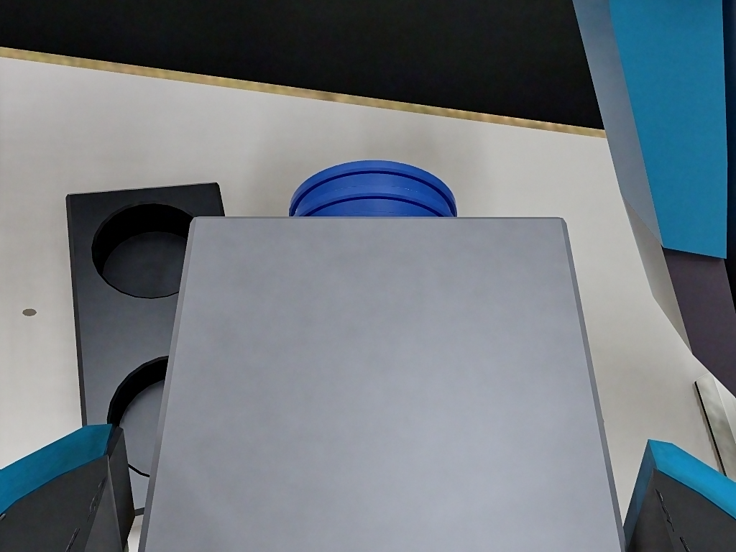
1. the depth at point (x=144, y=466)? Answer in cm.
Around 24.4 cm.
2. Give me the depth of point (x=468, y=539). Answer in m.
Around 0.089 m.
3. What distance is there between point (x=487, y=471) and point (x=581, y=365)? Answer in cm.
Around 2.4 cm.
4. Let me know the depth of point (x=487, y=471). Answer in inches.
Around 3.7 in.
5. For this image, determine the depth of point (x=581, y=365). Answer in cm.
Around 10.2 cm.
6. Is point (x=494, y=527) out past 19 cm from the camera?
No.
